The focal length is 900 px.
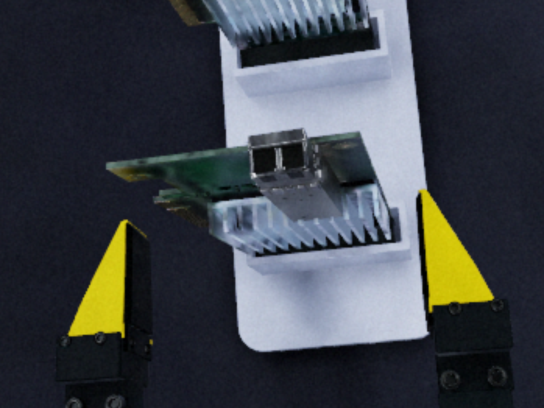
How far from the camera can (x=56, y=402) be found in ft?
1.215

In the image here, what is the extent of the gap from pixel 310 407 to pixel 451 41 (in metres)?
0.159

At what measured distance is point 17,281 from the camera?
385 mm

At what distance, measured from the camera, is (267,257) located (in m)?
0.332

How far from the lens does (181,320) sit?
36.7 centimetres

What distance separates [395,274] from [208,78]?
0.118m

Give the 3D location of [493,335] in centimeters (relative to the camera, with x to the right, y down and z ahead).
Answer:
(5.9, 3.5, 23.7)

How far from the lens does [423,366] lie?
34.4 centimetres

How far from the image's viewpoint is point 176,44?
39.4 centimetres

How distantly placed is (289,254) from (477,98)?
10.3 centimetres

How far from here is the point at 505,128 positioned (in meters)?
0.358

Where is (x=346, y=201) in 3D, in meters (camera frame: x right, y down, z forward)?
(0.021, -0.001, 0.255)

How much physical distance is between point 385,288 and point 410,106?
0.074 metres

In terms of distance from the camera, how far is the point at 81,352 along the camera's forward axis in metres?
0.258

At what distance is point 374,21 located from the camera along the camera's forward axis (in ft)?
1.137

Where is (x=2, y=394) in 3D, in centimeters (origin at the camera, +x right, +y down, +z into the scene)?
(-11.3, 8.0, 37.6)
